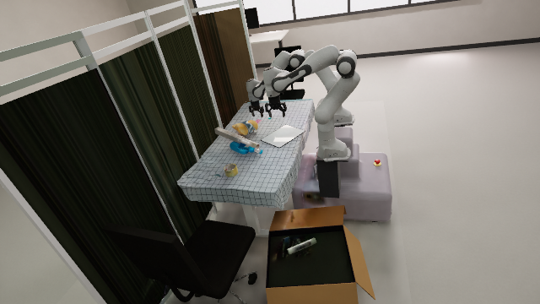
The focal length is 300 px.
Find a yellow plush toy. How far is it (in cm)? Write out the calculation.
Location: (249, 127)
Edges: (236, 130), (258, 124)
Size in pixels = √((258 − 236)² + (130 − 124)²) = 23 px
Real size ≈ 19.1 cm
Depth = focal length × real size / size in pixels = 300 × 19.1 / 23 = 249.1 cm
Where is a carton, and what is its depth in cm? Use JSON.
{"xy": [330, 277], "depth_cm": 162.9}
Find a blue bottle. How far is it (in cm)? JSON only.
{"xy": [243, 149], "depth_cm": 219.2}
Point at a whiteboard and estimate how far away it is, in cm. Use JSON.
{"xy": [284, 133], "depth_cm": 238.5}
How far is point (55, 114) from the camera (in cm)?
130.0
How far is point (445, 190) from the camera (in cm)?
246.1
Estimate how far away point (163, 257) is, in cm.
129.4
